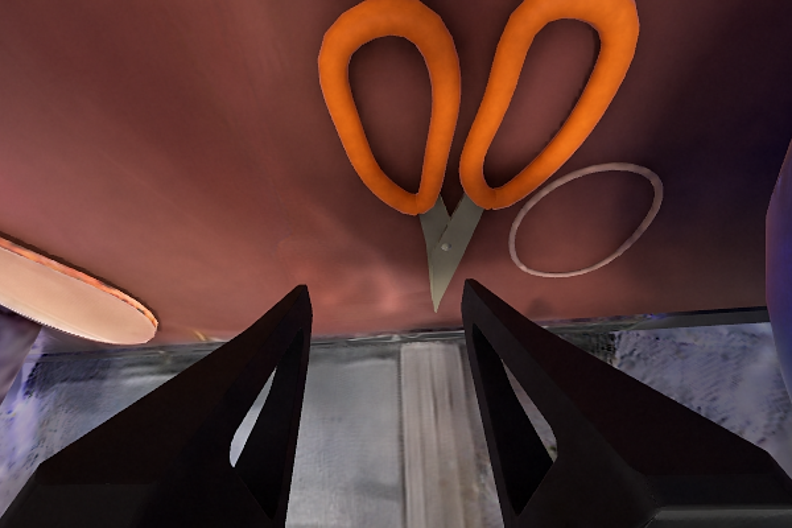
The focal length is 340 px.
(1) What's the lateral misalignment of the ring at x=643, y=169 relative to the jaws in mm?
Solution: right by 105 millimetres
(2) Where does the orange handled scissors at x=433, y=211 sit, left or right, with respect to the gripper?
Solution: right
(3) The wooden rice paddle at x=23, y=285: nearer than 100 millimetres to the end effector's fingertips? Answer yes or no.
Solution: no
